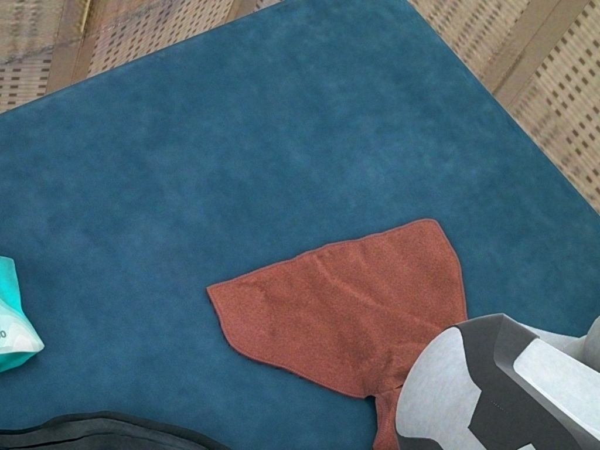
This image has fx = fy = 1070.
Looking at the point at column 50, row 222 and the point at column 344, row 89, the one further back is the point at column 344, row 89.
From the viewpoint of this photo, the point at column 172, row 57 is 105.9 cm away.
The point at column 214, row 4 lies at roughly 187.2 cm from the camera.
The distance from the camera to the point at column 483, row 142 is 113.3 cm.
